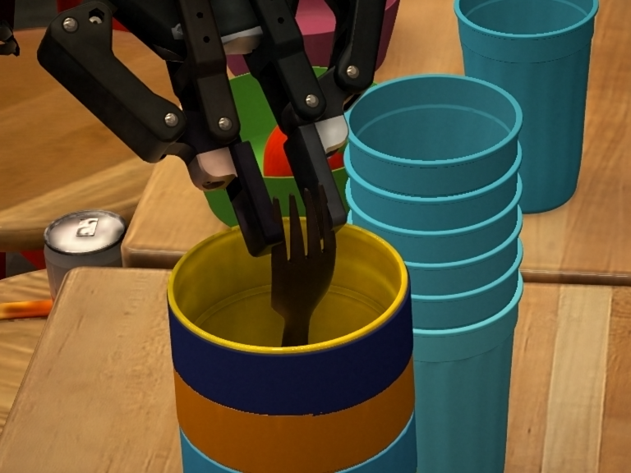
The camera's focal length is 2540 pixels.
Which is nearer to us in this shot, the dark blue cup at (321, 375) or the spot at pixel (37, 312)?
The dark blue cup at (321, 375)
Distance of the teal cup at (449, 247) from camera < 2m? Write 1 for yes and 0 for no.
1
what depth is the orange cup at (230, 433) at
Approx. 0.90m
